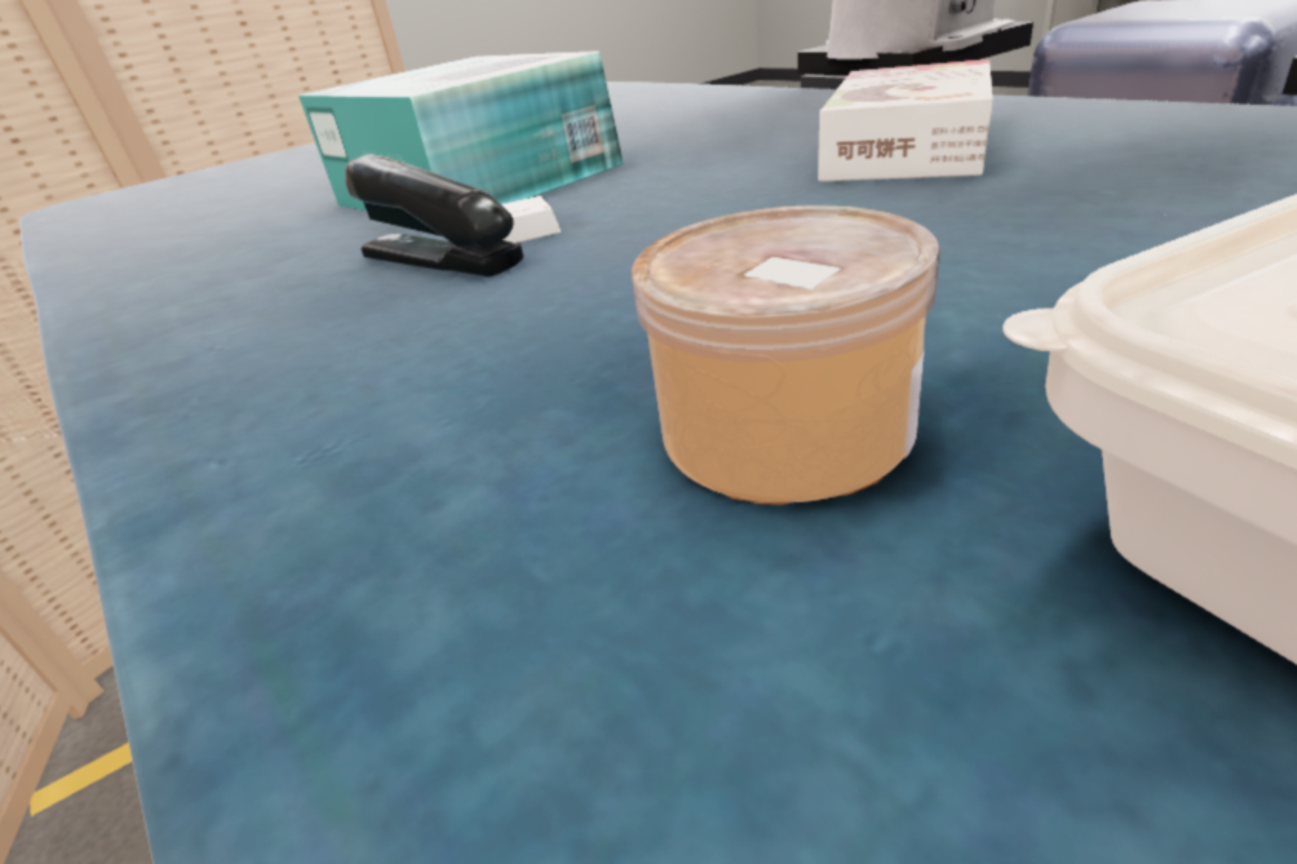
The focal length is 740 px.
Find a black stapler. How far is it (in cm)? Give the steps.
Location: (384, 194)
Edge pixels: (425, 267), (440, 175)
Apparent size = sqrt((440 - 425)**2 + (267 - 175)**2) = 93 px
Physical size ~ 5.3 cm
Depth = focal length * physical size / apparent size = 740 * 5.3 / 93 = 42.2 cm
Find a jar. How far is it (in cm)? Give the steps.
Location: (750, 421)
Edge pixels: (661, 422), (919, 406)
Apparent size = sqrt((919 - 661)**2 + (422 - 406)**2) = 258 px
Physical size ~ 7.5 cm
Depth = focal length * physical size / apparent size = 740 * 7.5 / 258 = 21.5 cm
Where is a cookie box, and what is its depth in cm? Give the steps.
Location: (943, 139)
Edge pixels: (819, 124), (990, 117)
Apparent size = sqrt((990 - 819)**2 + (124 - 117)**2) = 171 px
Physical size ~ 10.0 cm
Depth = focal length * physical size / apparent size = 740 * 10.0 / 171 = 43.3 cm
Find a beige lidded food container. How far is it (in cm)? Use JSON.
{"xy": [1240, 542], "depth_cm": 14.3}
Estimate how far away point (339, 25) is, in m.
1.239
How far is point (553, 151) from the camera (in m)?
0.550
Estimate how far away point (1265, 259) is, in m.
0.170
